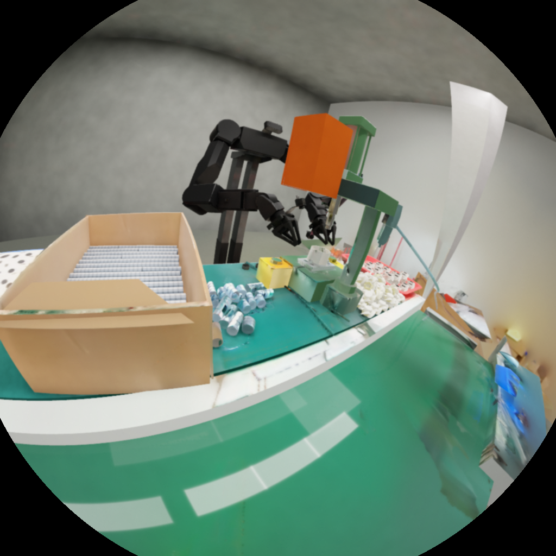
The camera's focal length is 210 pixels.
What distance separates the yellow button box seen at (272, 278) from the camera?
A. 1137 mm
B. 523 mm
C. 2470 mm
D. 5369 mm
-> B. 523 mm
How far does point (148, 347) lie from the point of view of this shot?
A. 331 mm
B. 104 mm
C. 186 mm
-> C. 186 mm
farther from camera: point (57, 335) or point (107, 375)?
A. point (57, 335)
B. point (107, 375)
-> B. point (107, 375)
